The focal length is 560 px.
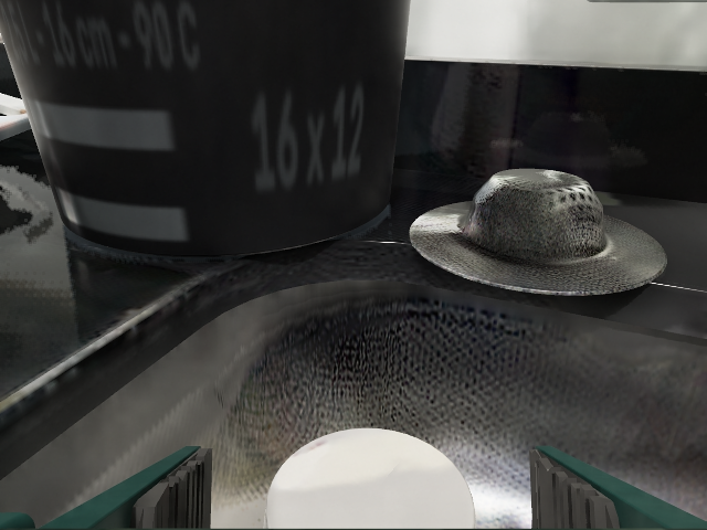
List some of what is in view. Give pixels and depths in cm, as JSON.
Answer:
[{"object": "sink strainer", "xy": [485, 239], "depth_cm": 20.0}]

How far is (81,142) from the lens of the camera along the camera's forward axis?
182 millimetres

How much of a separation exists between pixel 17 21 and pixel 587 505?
20.4 cm

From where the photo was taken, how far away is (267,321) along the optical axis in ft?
0.733

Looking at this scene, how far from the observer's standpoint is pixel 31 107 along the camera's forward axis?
193 mm

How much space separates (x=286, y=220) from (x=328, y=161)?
25mm

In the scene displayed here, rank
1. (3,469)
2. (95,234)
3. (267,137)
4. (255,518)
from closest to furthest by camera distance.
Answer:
1. (3,469)
2. (267,137)
3. (95,234)
4. (255,518)

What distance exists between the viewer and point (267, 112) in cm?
17.6

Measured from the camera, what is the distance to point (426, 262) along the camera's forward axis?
0.214 meters

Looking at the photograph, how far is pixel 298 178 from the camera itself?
0.627 feet

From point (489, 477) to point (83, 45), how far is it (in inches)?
8.75

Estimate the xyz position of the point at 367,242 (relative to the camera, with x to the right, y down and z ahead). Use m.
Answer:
(0.005, -0.009, 0.216)

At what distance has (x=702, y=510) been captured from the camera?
0.209 metres

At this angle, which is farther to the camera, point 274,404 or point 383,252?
point 274,404

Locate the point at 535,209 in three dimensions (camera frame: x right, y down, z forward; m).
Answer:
(0.062, -0.019, 0.189)

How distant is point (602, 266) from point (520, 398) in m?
0.066

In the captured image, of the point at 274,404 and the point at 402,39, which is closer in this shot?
the point at 402,39

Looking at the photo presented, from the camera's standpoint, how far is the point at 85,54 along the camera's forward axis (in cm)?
16.5
